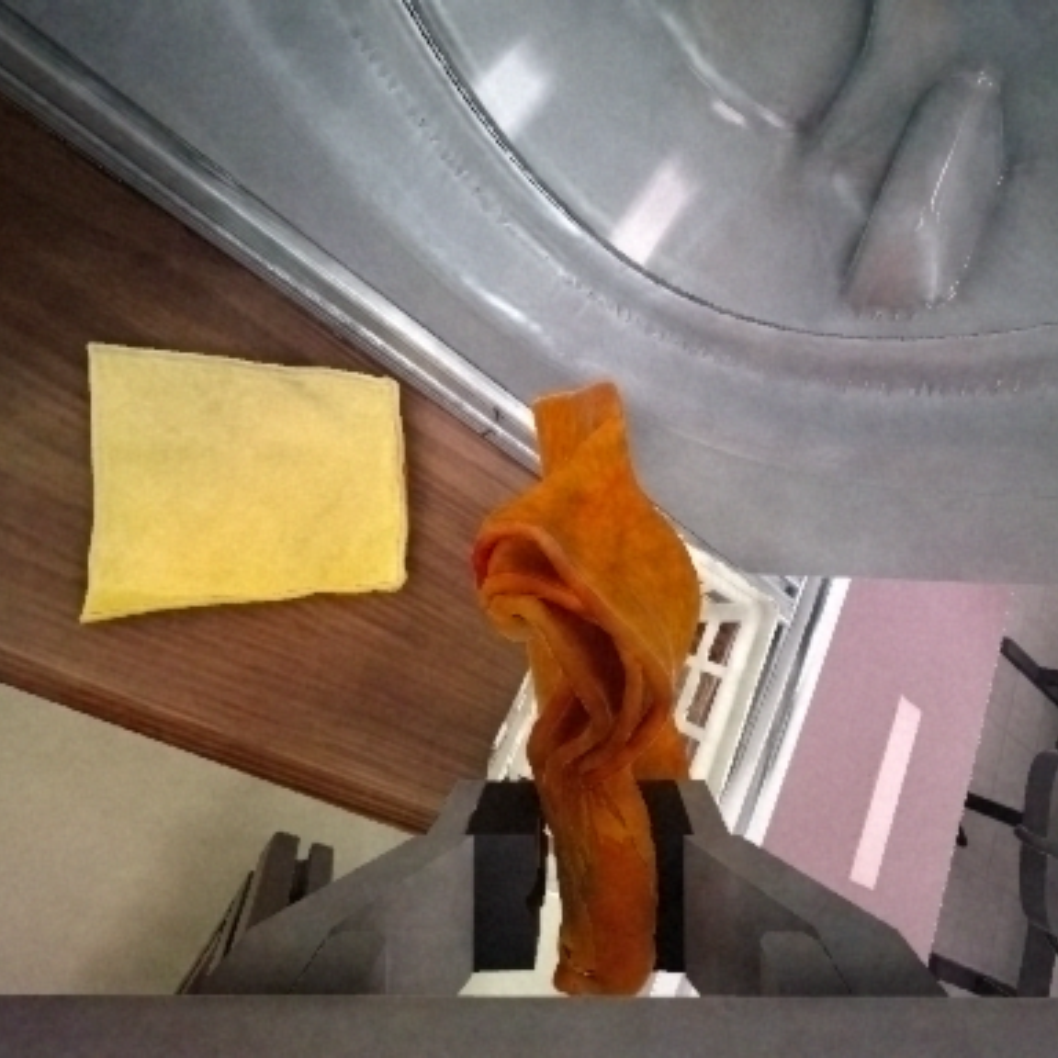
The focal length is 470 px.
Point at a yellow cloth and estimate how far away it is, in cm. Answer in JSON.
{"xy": [166, 450], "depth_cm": 17.5}
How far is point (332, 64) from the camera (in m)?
0.123
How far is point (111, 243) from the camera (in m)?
0.178
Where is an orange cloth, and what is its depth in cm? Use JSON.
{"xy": [585, 596], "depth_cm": 5.6}
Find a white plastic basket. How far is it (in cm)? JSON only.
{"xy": [734, 676], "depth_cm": 23.0}
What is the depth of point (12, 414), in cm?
16.3
